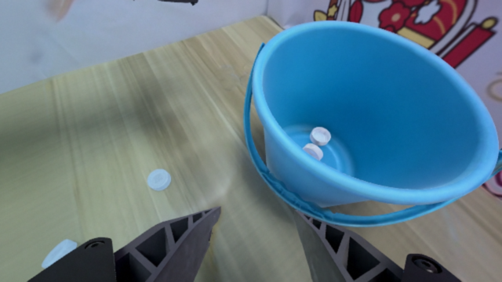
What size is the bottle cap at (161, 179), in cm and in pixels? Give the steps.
Actual size ≈ 3.4 cm
Edges: (147, 179), (170, 179)
Size in the image = 170 - 147 = 23 px
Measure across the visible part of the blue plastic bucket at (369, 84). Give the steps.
Actual size ≈ 22.2 cm
Edges: (372, 26), (372, 226)
Size in the image = 226 - 26 = 200 px
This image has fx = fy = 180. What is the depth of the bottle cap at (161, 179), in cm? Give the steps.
Depth = focal length · actual size / size in the image = 180 · 3.4 / 23 = 26.6 cm
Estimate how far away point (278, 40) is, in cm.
19.0
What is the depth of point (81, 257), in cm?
4.8
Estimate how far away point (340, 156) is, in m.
0.325
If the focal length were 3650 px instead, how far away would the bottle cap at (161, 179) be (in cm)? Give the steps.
Depth = focal length · actual size / size in the image = 3650 · 3.4 / 23 = 539.6 cm
